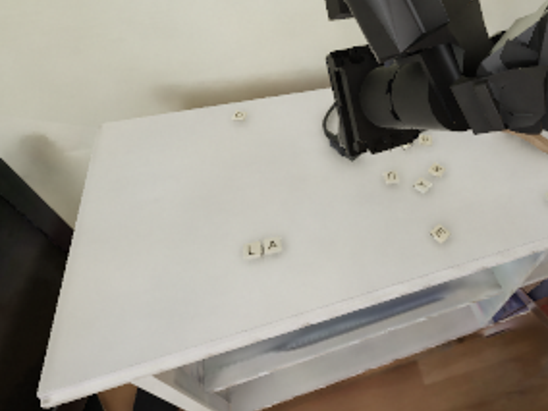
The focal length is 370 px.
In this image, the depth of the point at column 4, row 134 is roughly 0.751m.
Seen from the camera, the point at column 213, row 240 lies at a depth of 0.464m.
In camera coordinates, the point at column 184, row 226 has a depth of 0.483m.
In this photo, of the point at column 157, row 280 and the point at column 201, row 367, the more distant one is the point at column 201, row 367.
